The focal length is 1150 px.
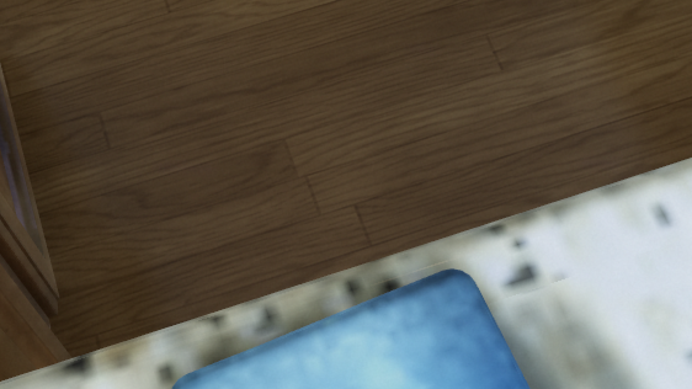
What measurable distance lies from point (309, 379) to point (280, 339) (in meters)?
0.016

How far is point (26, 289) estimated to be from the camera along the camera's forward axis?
1135mm

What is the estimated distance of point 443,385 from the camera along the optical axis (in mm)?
333

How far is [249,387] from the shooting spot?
1.095ft

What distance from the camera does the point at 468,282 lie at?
0.349 m

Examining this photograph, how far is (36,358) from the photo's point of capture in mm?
1021

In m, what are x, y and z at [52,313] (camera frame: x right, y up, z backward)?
(-0.309, -0.125, -1.205)

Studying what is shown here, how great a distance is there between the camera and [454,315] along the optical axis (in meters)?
0.343

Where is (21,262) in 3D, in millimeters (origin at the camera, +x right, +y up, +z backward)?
(-307, -65, -1084)

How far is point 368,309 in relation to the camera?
344mm

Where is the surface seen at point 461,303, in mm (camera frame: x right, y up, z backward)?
(34, -33, -344)

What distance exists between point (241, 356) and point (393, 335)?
1.78 inches

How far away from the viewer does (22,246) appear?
1079 millimetres

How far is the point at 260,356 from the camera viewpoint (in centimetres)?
33.9
